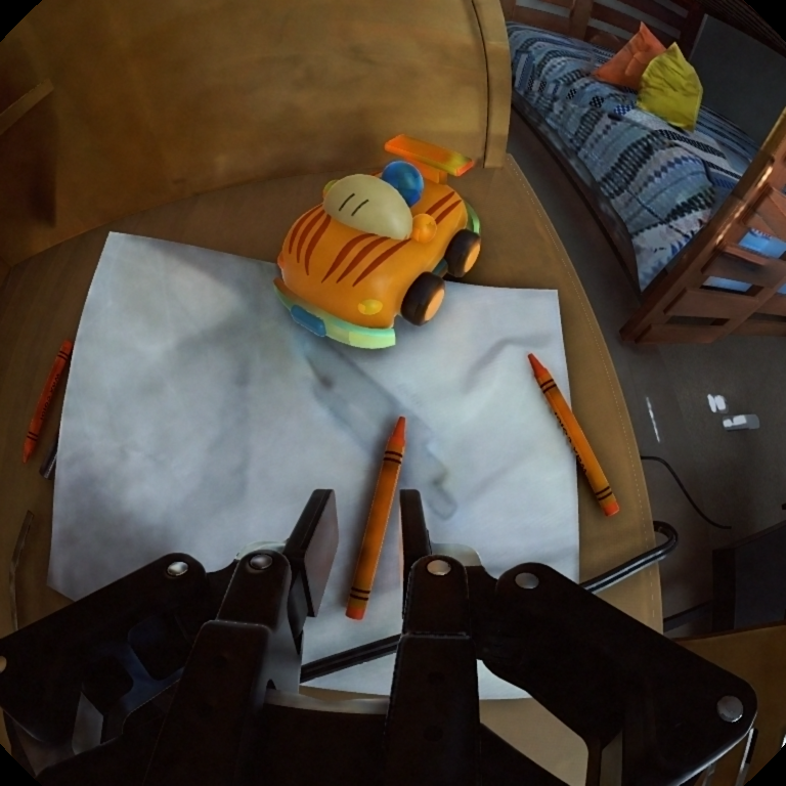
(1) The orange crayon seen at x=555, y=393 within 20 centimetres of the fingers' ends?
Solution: yes
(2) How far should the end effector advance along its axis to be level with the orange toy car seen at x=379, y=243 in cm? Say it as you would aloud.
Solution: six centimetres
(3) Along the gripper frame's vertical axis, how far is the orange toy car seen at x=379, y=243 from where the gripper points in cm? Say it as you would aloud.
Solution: up by nine centimetres
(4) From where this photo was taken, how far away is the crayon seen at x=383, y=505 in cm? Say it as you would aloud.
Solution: fifteen centimetres
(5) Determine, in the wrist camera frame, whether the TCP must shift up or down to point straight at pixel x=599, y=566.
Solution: down
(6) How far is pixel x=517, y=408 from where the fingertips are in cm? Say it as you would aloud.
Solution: nine centimetres
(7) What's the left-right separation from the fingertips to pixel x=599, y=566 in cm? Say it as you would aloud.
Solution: right by eleven centimetres
